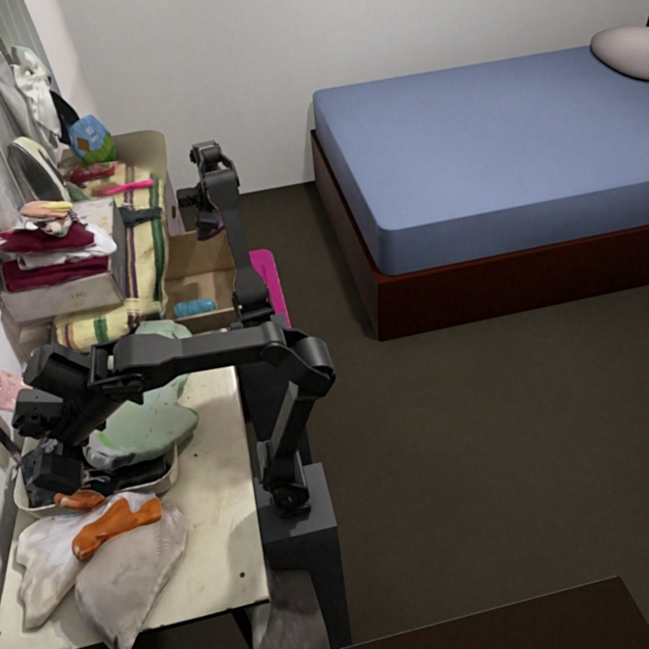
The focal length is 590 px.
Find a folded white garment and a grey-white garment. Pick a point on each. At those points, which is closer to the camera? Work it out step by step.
Folded white garment: pixel (95, 250), depth ≈ 135.0 cm
Grey-white garment: pixel (138, 577), depth ≈ 99.7 cm
Depths: 99.7 < 135.0
Closer to the camera: grey-white garment
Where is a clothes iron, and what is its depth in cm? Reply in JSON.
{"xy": [37, 160], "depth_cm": 158.2}
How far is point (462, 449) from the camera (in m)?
2.029
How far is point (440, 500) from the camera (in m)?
1.900
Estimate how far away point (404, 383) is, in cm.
225.9
